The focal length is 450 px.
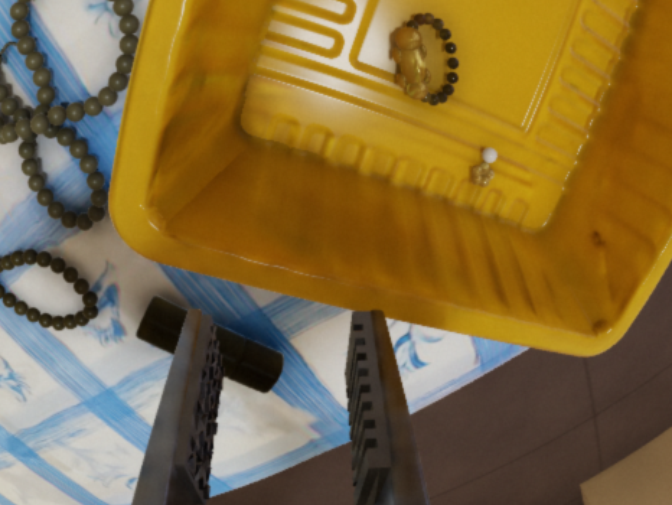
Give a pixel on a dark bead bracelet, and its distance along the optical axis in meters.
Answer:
[33,312], 0.205 meters

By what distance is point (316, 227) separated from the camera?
158mm

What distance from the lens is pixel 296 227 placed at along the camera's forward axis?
6.06 inches

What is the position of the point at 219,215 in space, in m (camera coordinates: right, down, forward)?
(-0.038, -0.012, 0.144)

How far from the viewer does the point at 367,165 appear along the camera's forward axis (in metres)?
0.19

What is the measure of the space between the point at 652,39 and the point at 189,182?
0.21 m

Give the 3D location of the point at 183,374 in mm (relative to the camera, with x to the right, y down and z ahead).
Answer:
(-30, 25, 85)

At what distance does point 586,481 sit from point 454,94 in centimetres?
180.5

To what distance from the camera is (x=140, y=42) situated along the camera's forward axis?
10.2cm

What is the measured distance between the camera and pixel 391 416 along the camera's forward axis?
81 millimetres

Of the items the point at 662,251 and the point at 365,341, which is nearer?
the point at 365,341

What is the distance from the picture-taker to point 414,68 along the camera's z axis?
163mm

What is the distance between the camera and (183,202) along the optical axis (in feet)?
0.47

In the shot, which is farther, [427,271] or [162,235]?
[427,271]

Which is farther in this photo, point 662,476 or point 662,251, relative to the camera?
point 662,476

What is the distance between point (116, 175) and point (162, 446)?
81 mm

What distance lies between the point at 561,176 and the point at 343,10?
13.0cm

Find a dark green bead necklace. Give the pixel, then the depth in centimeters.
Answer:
[19,12], 13.4 centimeters

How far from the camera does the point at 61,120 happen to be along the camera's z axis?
0.16m
